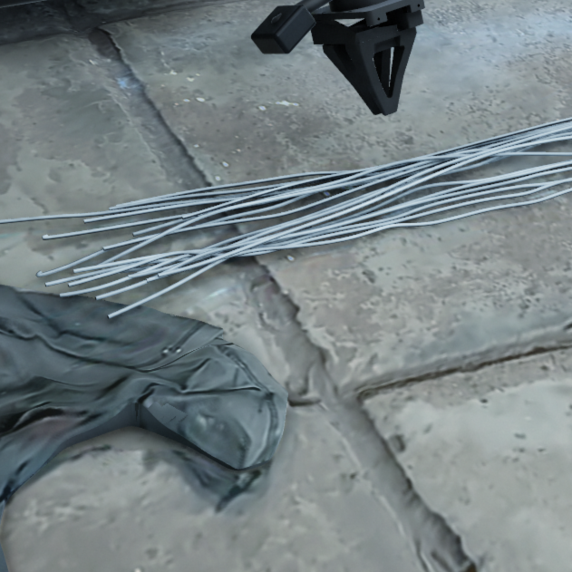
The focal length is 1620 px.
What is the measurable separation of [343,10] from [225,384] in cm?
38.2

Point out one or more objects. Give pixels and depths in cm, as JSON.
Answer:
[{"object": "silver wire", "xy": [152, 202], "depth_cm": 142.1}]

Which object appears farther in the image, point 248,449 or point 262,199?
point 262,199

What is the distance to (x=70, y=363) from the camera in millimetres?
1259

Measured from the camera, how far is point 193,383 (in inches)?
48.01

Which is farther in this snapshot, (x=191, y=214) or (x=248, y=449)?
(x=191, y=214)

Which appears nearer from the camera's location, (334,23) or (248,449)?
(248,449)

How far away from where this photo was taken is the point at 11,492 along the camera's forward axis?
3.775 ft

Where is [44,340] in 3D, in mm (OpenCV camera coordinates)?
(-190, 43, 1274)

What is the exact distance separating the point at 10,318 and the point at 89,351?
74 millimetres

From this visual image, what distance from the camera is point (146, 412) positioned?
1197mm

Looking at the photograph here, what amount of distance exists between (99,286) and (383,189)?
10.98 inches

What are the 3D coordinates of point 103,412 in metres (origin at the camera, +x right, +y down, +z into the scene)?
(-0.135, 0.094, 1.201)

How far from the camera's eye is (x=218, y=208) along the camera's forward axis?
1.398m

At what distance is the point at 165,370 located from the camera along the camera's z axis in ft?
4.087

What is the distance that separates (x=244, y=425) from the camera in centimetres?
119.3

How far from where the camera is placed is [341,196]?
1.440m

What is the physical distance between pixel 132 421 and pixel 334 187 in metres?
0.343
